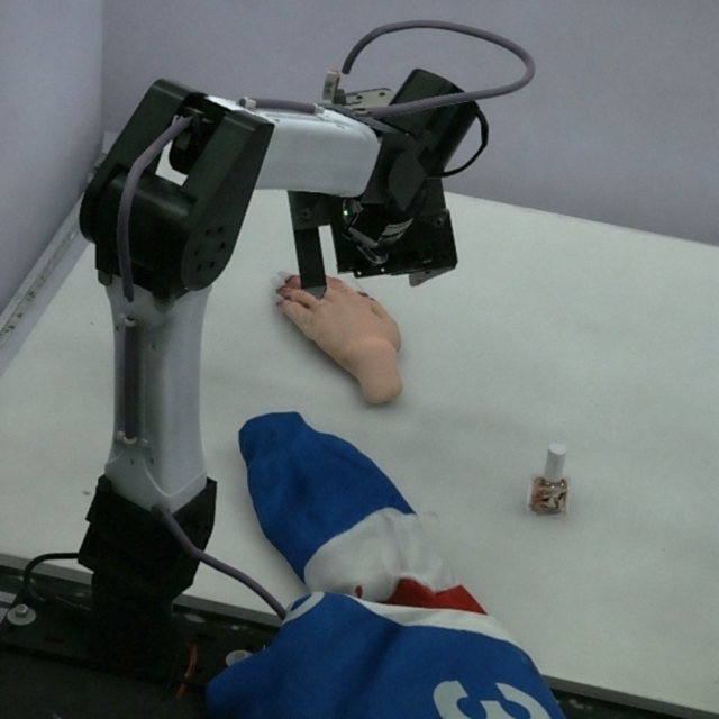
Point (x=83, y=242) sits 7.8 feet from the camera.
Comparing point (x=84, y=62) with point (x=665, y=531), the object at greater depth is point (x=84, y=62).
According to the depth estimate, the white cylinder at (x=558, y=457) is 6.6 feet from the camera.
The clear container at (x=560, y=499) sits 6.7 feet from the camera.
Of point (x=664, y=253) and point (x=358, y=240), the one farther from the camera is point (x=664, y=253).
